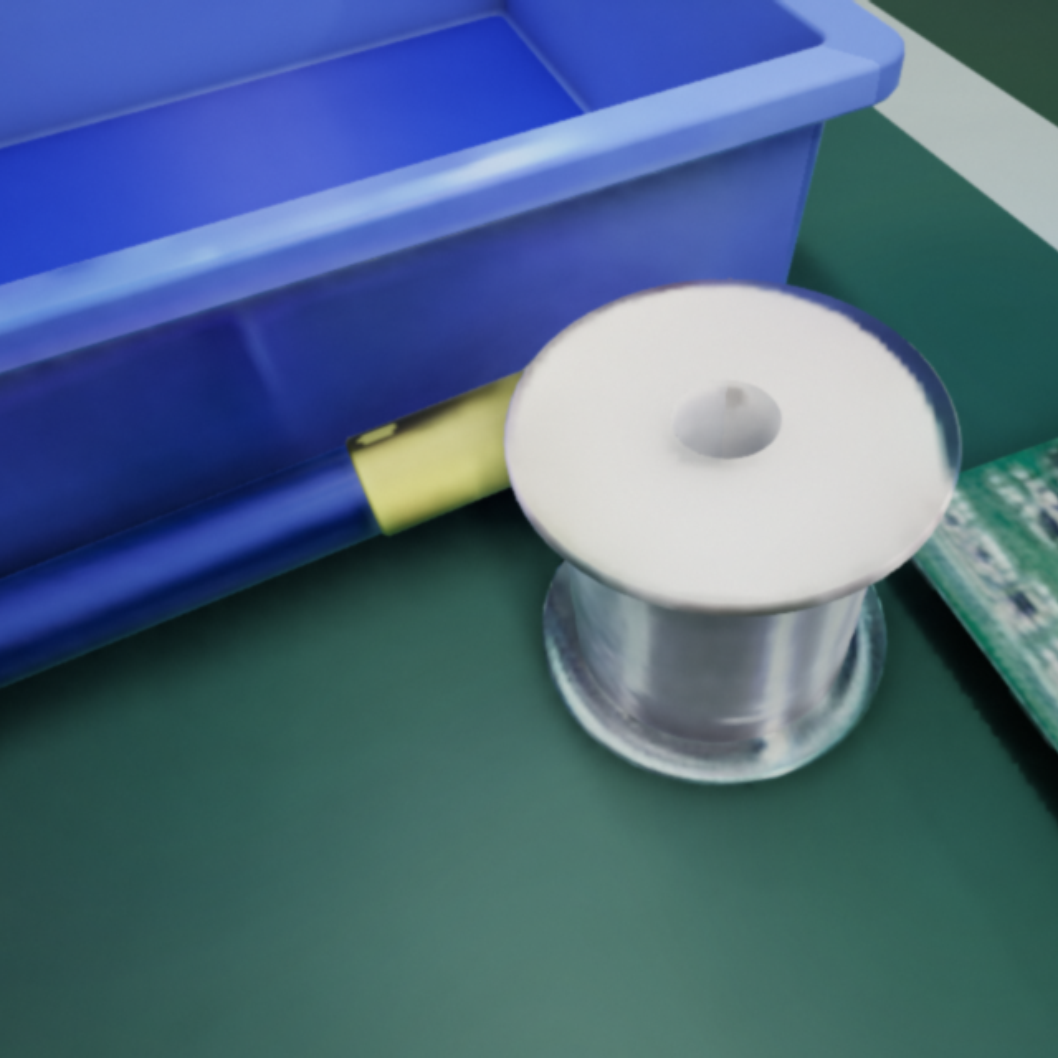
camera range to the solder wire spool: 14.9 cm
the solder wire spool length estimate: 9.3 cm
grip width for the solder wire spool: 6.0 cm
